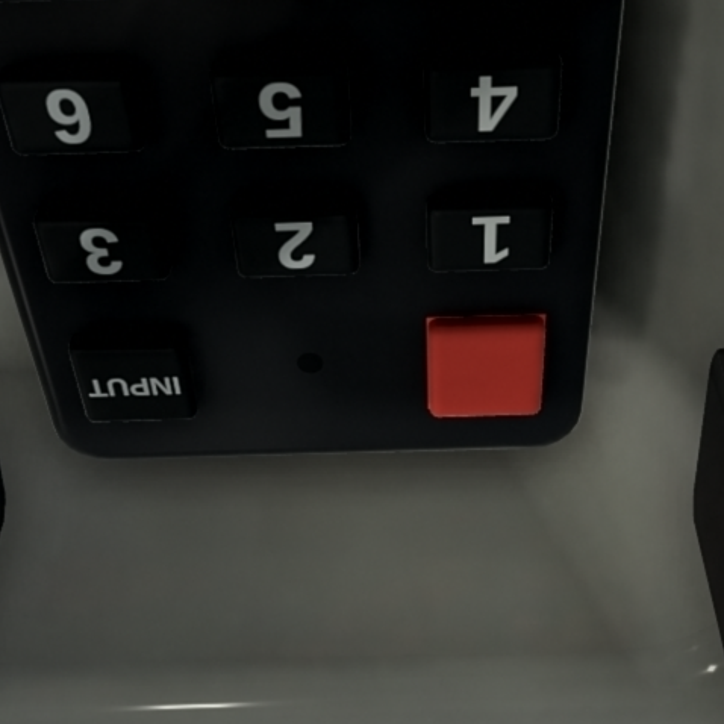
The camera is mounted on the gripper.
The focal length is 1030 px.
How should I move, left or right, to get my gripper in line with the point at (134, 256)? left
